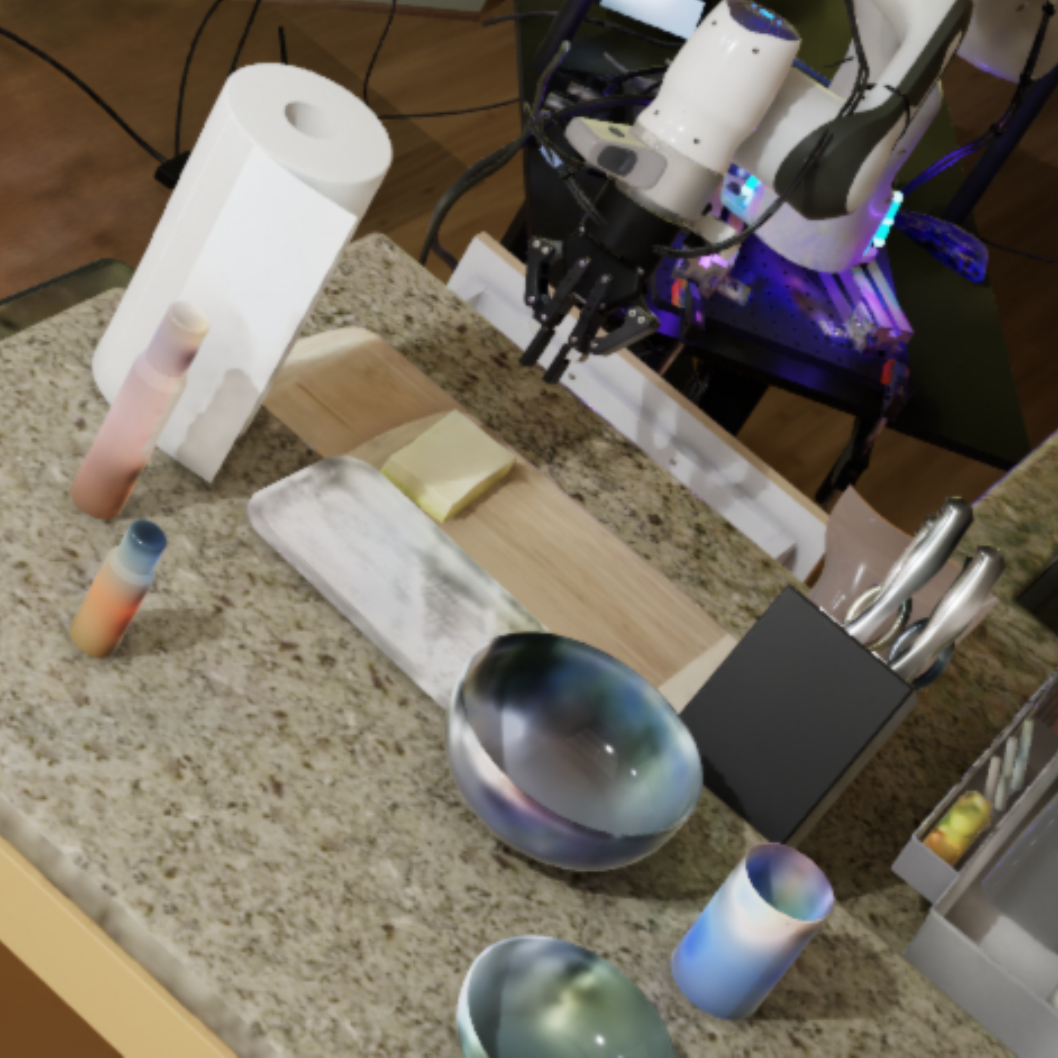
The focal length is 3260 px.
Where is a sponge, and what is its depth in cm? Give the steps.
Pixel: (450, 484)
Edge pixels: (418, 437), (480, 493)
Apparent size = √((480 - 418)² + (493 - 437)²) = 84 px
Real size ≈ 7.1 cm
Depth = focal length × real size / apparent size = 3260 × 7.1 / 84 = 275.5 cm
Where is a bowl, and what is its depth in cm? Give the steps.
Pixel: (616, 798)
Edge pixels: (469, 655), (660, 846)
Apparent size = √((660 - 469)² + (846 - 655)²) = 270 px
Real size ≈ 19.7 cm
Depth = focal length × real size / apparent size = 3260 × 19.7 / 270 = 237.9 cm
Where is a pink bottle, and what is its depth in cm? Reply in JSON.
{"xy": [142, 416], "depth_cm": 234.1}
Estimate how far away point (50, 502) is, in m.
2.396
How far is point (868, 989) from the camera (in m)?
2.394
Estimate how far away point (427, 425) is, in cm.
281.1
